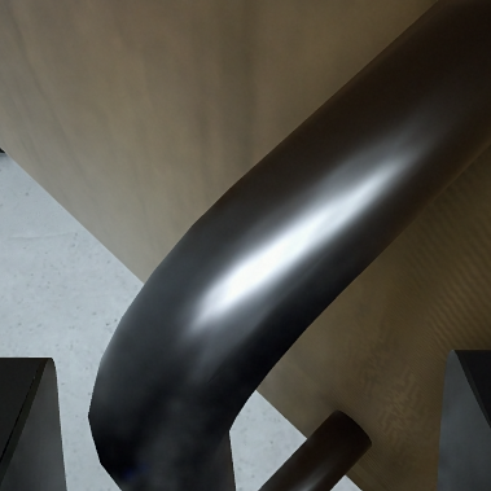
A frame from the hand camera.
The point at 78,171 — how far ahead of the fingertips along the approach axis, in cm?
8.9
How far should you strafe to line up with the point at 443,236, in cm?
right: 1.6
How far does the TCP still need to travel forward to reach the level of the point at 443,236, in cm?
0.5
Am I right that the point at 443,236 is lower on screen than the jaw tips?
no
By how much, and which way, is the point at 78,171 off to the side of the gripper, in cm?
left: 3.1
